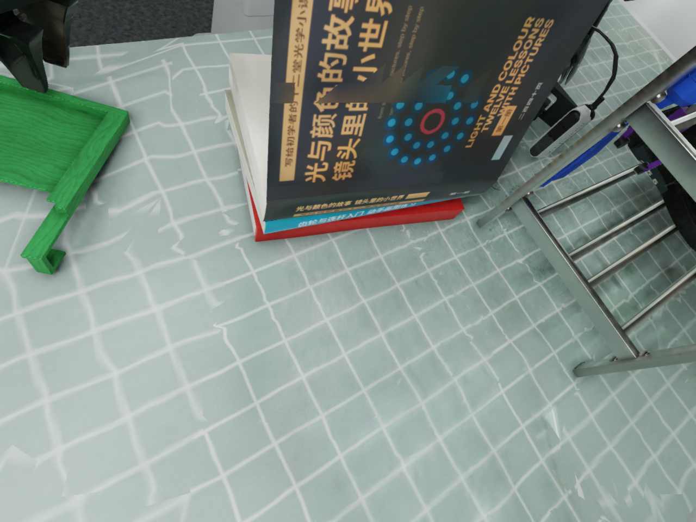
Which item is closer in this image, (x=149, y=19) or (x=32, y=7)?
(x=32, y=7)

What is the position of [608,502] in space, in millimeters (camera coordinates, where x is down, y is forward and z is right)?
(259, 395, 279)

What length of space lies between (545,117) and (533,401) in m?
0.373

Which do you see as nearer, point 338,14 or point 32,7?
point 338,14

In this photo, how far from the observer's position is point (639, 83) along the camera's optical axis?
787mm

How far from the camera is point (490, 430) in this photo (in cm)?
38.7

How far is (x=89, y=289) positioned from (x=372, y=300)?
10.59 inches

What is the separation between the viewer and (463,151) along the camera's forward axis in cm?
35.5

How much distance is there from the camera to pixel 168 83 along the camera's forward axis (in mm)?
439

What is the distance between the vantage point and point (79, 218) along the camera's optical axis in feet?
1.149

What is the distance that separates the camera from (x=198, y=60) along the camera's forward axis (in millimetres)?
465

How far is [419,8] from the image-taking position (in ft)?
0.779

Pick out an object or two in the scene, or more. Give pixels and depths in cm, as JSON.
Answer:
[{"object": "green tray", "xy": [41, 129], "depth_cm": 36.1}, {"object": "metal shoe rack", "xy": [645, 113], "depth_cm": 30.3}]

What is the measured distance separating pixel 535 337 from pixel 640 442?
0.170 m

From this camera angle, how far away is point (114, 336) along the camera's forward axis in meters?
0.320

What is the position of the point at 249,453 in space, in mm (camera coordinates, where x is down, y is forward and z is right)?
(165, 316, -84)

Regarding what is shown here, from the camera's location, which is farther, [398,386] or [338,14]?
[398,386]

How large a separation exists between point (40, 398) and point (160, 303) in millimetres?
109
